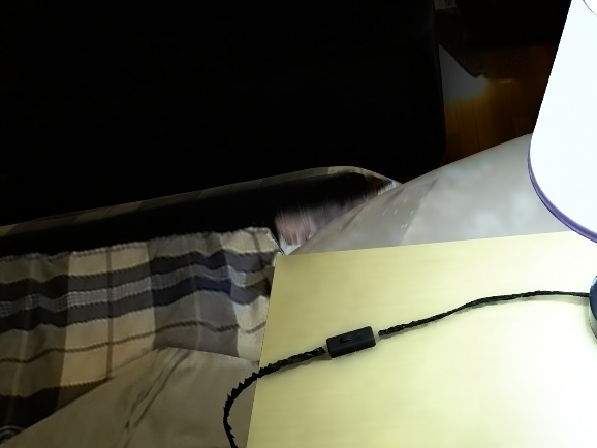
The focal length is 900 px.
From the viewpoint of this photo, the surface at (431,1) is 2.46 m away.
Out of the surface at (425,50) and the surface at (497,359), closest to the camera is the surface at (497,359).
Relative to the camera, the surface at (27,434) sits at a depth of 1.51 m.
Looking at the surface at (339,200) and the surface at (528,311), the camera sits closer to the surface at (528,311).
